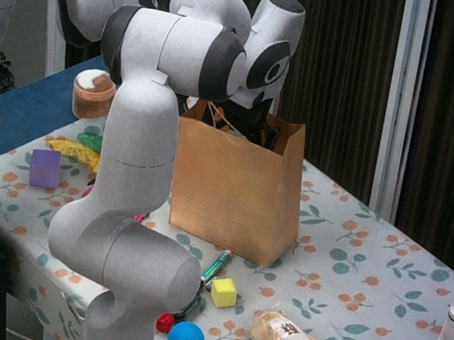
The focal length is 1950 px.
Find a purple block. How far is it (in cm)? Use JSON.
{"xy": [41, 170], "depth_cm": 361.0}
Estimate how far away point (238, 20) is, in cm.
293.5
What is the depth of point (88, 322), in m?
3.018
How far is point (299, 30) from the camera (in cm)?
327.0
